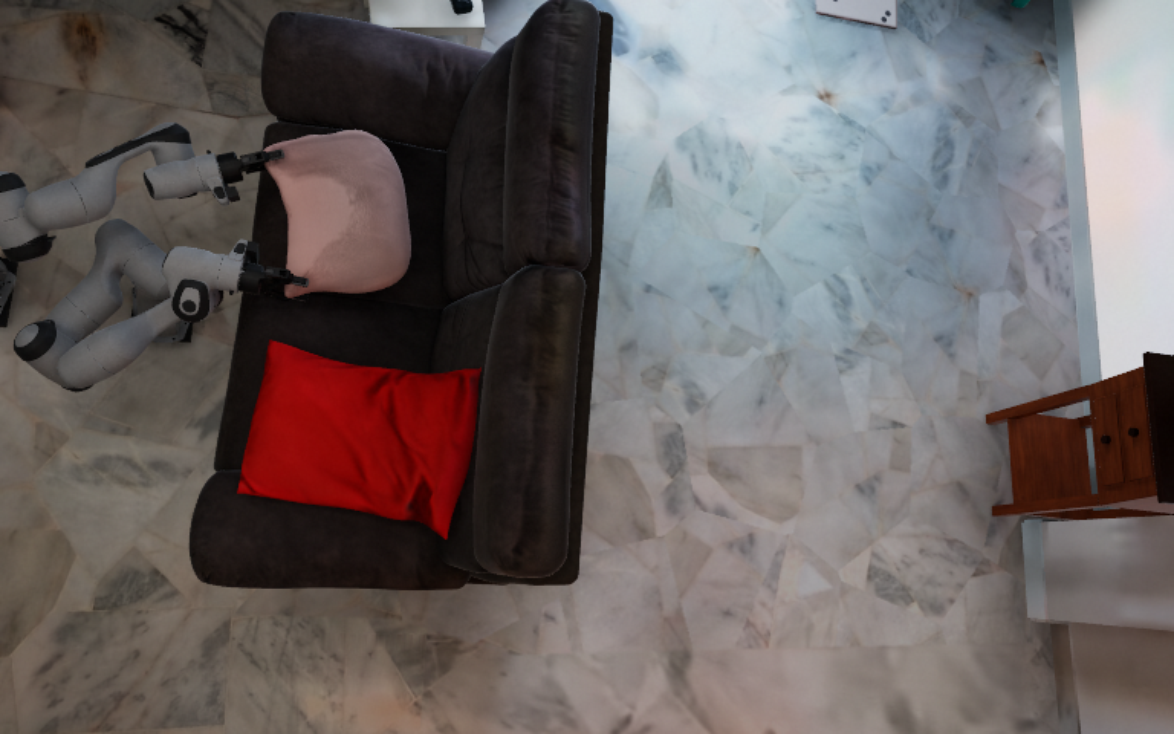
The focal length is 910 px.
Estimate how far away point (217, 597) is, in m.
2.615
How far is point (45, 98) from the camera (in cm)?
278.3
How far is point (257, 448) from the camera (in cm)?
219.9
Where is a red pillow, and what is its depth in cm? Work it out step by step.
Position in the image: (366, 416)
Opposite edges: (255, 408), (470, 455)
Size in pixels = √((470 - 255)² + (455 - 408)²) = 220 px
Physical size ≈ 55.5 cm
Depth = focal length × physical size / size in pixels = 910 × 55.5 / 220 = 229.6 cm
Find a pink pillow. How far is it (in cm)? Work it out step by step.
Position in the image: (347, 178)
Opposite edges: (328, 134), (352, 293)
Size in pixels = √((352 - 328)² + (293 - 134)²) = 161 px
Physical size ≈ 41.8 cm
Depth = focal length × physical size / size in pixels = 910 × 41.8 / 161 = 236.3 cm
